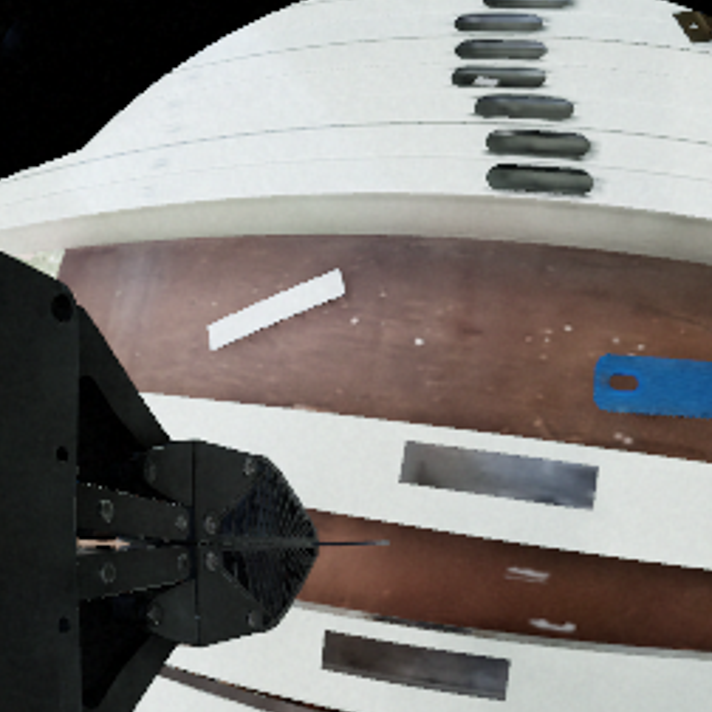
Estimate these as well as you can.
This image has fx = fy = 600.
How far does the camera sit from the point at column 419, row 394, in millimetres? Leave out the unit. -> 262
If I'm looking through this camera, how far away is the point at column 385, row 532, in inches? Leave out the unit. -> 9.8
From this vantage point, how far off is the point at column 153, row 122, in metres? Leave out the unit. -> 0.321
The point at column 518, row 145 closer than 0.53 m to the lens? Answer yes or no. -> Yes.
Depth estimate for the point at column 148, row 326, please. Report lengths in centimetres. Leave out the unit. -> 32.8
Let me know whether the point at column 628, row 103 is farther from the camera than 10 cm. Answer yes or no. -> Yes.
